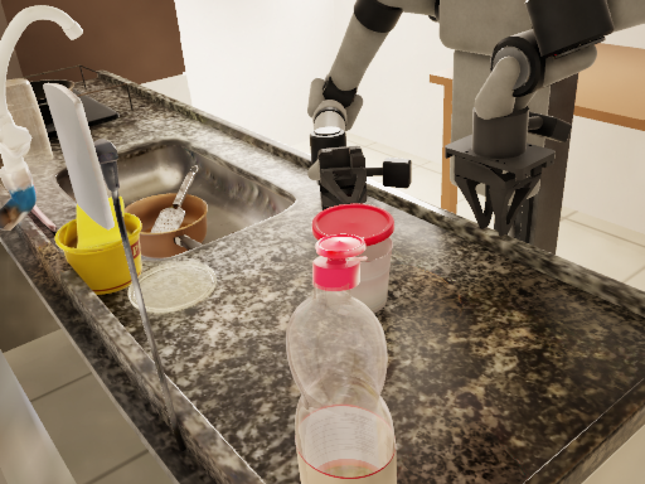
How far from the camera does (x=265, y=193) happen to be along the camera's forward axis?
1.318 metres

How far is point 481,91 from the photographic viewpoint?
64.2 centimetres

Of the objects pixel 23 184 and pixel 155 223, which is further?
pixel 155 223

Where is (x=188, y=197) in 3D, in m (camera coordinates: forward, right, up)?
(1.392, -0.293, 0.098)

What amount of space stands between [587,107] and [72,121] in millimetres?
1671

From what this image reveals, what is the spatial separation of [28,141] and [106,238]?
183 millimetres

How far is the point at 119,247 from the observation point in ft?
3.035

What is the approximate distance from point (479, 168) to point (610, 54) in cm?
200.1

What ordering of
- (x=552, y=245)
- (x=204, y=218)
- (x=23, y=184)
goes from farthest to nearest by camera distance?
(x=552, y=245), (x=204, y=218), (x=23, y=184)

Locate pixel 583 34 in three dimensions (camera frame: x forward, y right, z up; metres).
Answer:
(0.548, 0.224, 0.178)

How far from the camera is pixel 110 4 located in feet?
6.977

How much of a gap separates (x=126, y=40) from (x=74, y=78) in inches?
8.73

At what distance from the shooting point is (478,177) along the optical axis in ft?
2.256

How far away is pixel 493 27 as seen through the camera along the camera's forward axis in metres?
1.056

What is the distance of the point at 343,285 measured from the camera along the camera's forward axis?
1.447 feet

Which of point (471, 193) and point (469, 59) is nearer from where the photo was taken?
point (471, 193)

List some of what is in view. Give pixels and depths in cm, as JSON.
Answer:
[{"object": "tap", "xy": [13, 177], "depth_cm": 99.2}, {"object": "clear round plastic lid", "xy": [170, 293], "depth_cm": 94.5}, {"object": "oil bottle", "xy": [347, 390], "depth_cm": 45.1}, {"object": "white slab", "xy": [79, 164], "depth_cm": 57.0}]

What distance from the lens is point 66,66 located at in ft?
6.914
